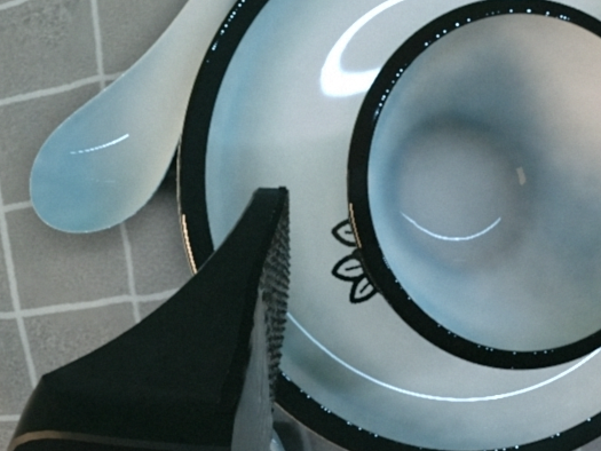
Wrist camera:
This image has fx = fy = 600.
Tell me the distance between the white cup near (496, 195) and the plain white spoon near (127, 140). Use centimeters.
12.1

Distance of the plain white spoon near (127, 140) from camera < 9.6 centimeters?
No

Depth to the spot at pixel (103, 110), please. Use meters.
0.187

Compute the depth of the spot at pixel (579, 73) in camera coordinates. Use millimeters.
128

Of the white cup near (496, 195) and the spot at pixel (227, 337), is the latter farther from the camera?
No

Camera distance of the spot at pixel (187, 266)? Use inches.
7.7

